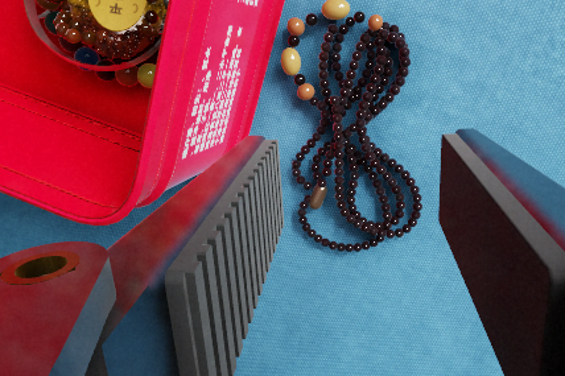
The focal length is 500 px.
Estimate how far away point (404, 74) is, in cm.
15.6
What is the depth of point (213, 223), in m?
0.064
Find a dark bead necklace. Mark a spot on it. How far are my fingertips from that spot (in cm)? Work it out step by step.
Where the fingertips would meet: at (359, 180), depth ≈ 11.1 cm
Dark bead necklace: at (384, 58), depth ≈ 15.6 cm
Ahead = object depth - fingertip depth = 15.6 - 11.1 = 4.5 cm
Right of the fingertips ≈ 1.3 cm
Down from the fingertips ≈ -4.0 cm
Straight-line distance = sqrt(ahead^2 + right^2 + down^2) = sqrt(4.5^2 + 1.3^2 + (-4.0)^2) = 6.2 cm
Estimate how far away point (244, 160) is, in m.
0.092
